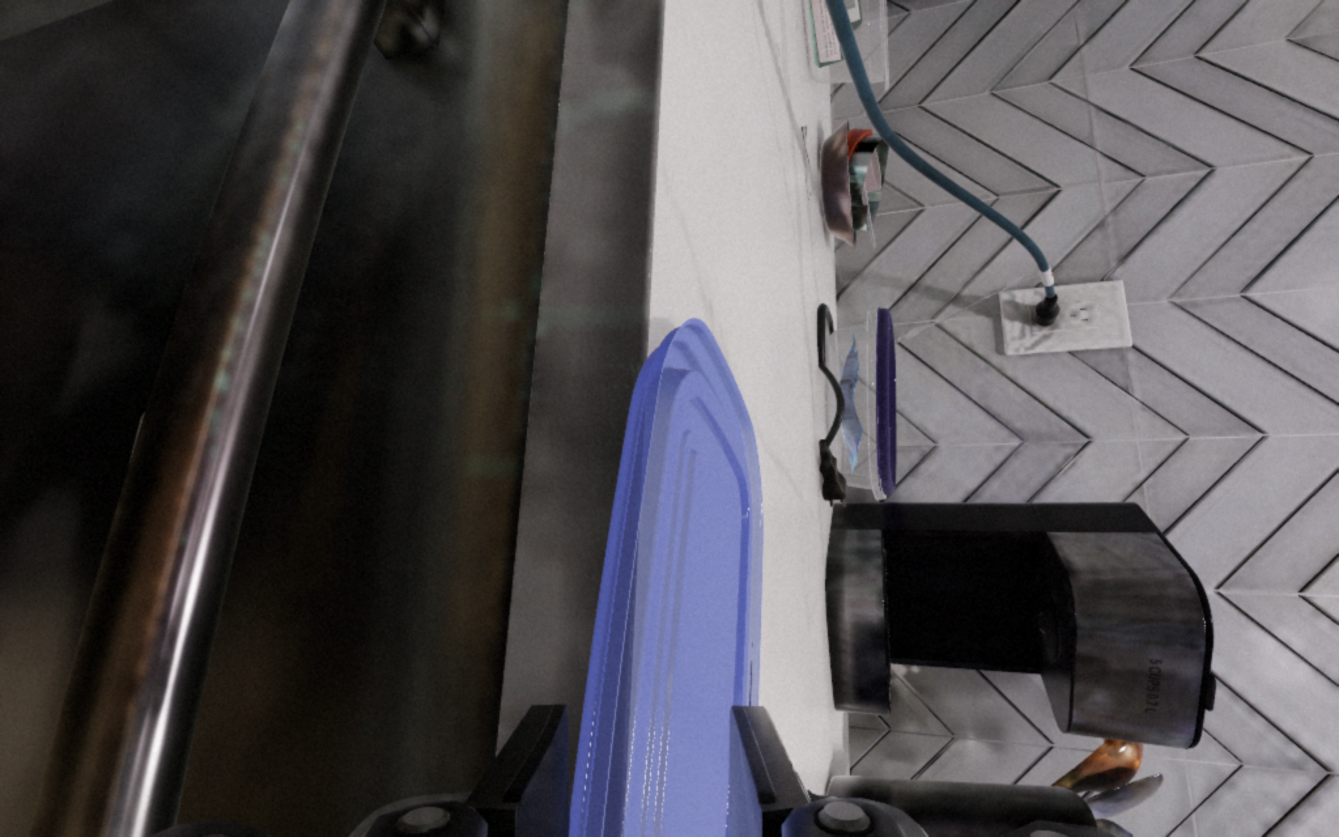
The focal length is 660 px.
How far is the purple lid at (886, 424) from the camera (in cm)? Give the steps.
Actual size ≈ 16.7 cm
Edge pixels: (886, 308), (886, 495)
Size in the image = 495 - 308 = 187 px
Depth = focal length × actual size / size in the image = 660 × 16.7 / 187 = 58.9 cm
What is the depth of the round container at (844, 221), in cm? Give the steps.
Actual size ≈ 10.4 cm
Edge pixels: (833, 132), (840, 239)
Size in the image = √((840 - 833)² + (239 - 132)²) = 107 px
Depth = focal length × actual size / size in the image = 660 × 10.4 / 107 = 64.1 cm
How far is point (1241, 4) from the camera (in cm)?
75.3
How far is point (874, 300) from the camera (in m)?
0.80
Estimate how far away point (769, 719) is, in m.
0.10
